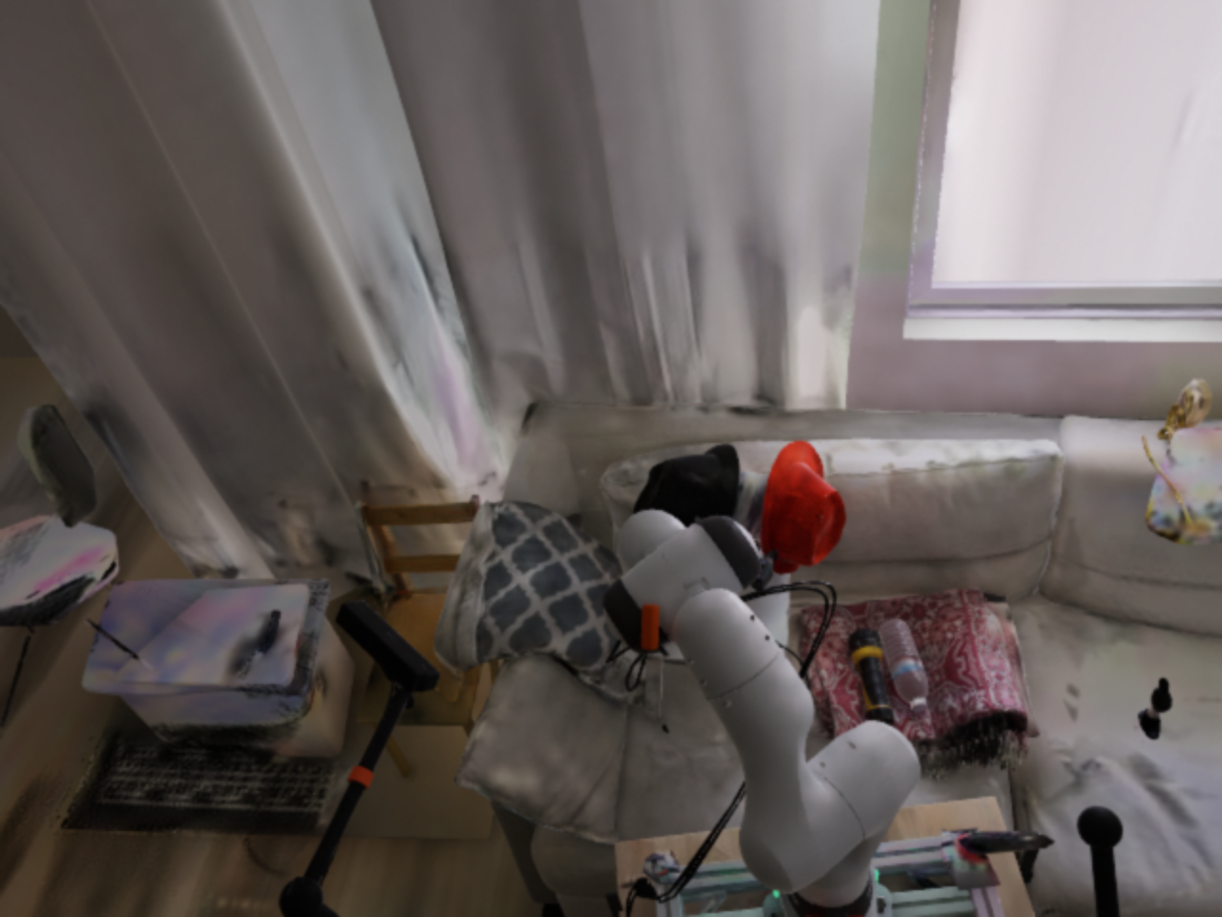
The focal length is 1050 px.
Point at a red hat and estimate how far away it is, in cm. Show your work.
Location: (812, 516)
Endpoints: (798, 565), (811, 445)
Size in pixels = sqrt((811 - 798)^2 + (565 - 445)^2) = 121 px
Actual size: about 23.0 cm
Depth = focal length * actual size / size in pixels = 1050 * 23.0 / 121 = 199.6 cm
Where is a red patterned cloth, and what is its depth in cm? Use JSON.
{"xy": [972, 692], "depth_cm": 198.0}
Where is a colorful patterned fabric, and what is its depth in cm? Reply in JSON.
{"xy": [1190, 453], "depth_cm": 197.6}
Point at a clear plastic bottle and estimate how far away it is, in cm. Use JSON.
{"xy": [917, 679], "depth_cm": 204.7}
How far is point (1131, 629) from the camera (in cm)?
220.6
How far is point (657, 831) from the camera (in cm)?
202.0
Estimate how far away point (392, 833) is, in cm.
260.5
